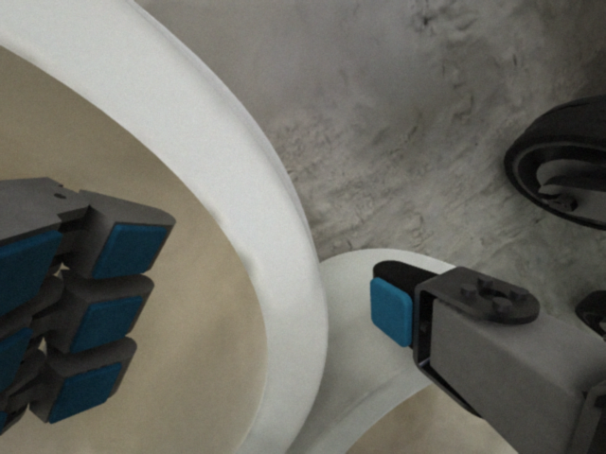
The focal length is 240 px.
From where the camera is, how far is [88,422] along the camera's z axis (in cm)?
14.0

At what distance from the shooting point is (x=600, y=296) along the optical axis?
401 mm

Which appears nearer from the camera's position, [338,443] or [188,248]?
[338,443]

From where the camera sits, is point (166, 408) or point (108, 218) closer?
point (108, 218)

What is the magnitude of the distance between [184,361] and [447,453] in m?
0.248

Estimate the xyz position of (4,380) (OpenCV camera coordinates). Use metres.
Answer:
(-0.086, 0.044, 0.070)

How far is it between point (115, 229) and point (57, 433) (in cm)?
14.4

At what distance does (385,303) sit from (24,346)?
0.113 m

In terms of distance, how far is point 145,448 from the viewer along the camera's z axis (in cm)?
12.7

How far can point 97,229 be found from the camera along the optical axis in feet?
0.264

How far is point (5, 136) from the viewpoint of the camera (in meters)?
0.130

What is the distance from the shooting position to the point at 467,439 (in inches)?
8.59

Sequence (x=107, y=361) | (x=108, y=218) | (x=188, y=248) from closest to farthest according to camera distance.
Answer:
(x=108, y=218) → (x=107, y=361) → (x=188, y=248)

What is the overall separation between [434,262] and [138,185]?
0.745ft

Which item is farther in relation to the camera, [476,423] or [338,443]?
[476,423]

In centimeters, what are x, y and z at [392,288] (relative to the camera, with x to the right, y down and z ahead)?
(3.2, 2.2, 8.6)

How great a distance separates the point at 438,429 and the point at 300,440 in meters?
0.207

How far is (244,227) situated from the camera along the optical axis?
0.062 meters

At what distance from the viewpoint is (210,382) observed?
0.473 feet

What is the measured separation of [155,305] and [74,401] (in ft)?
0.352

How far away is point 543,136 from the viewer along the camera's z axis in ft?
0.711

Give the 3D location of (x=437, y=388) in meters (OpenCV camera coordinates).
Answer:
(0.141, 0.169, 0.253)

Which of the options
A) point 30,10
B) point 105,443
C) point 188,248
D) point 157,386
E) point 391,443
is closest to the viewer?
point 30,10
